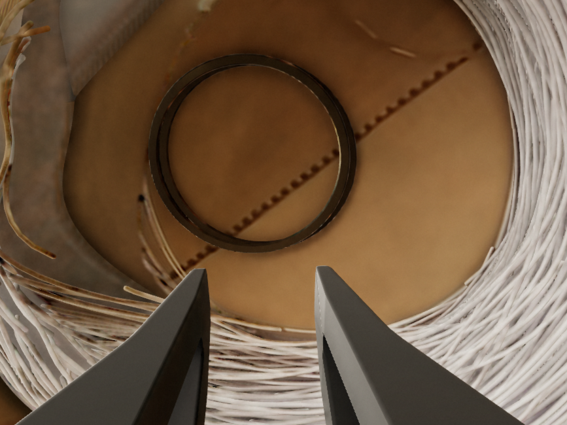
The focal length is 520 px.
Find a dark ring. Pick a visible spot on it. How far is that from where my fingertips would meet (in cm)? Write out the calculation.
Where the fingertips would meet: pixel (261, 289), depth ≈ 11.6 cm
Dark ring: pixel (341, 135), depth ≈ 23.1 cm
Ahead = object depth − fingertip depth = 23.1 − 11.6 = 11.5 cm
Right of the fingertips ≈ 3.5 cm
Down from the fingertips ≈ -4.3 cm
Straight-line distance = √(ahead² + right² + down²) = √(11.5² + 3.5² + (-4.3)²) = 12.8 cm
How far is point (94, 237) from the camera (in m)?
0.27
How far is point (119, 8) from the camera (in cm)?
21.9
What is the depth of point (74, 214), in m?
0.27
